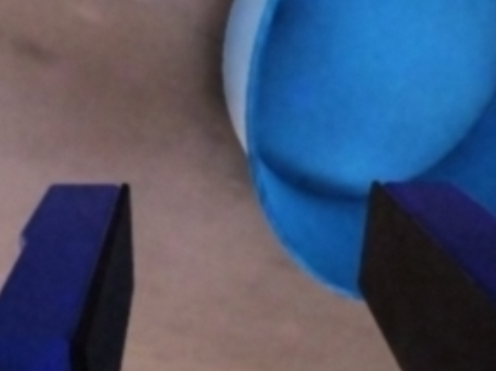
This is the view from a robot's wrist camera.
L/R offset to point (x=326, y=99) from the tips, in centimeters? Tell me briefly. Estimate: 3.2cm to the right.
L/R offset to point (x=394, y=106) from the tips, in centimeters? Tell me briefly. Estimate: 5.6cm to the right.
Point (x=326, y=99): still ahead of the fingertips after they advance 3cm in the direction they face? Yes.
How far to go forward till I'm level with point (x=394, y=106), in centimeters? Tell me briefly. 8.3cm or so.
